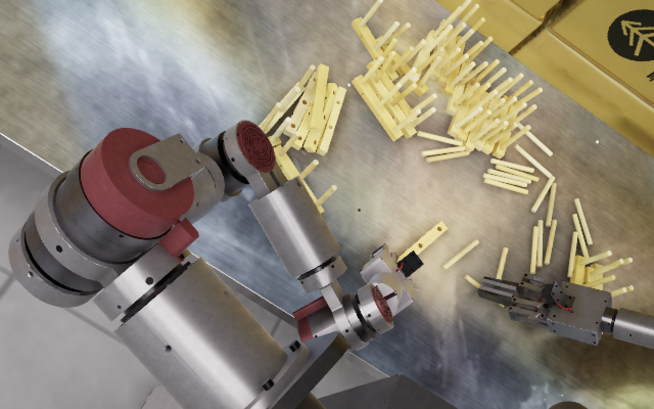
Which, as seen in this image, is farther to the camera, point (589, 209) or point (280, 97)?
point (589, 209)

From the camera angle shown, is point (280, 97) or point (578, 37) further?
point (578, 37)

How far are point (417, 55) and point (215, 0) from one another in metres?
0.40

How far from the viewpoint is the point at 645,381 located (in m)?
1.45

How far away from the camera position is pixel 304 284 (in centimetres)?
96.0

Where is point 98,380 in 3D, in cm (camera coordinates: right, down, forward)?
(-53.0, 40.9, 180.5)

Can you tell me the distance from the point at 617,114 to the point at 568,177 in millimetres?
223

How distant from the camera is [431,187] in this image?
4.661 feet

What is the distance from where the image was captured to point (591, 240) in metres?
1.50

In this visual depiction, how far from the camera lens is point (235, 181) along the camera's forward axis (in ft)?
3.12

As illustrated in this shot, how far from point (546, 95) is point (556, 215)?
0.26m

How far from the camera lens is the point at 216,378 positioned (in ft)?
2.17

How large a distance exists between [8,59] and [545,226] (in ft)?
3.25

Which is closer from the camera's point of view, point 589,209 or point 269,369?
point 269,369

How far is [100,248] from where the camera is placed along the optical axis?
2.157 ft

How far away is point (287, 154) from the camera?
1.33 m

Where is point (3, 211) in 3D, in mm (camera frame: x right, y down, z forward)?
(-770, 16, 1851)
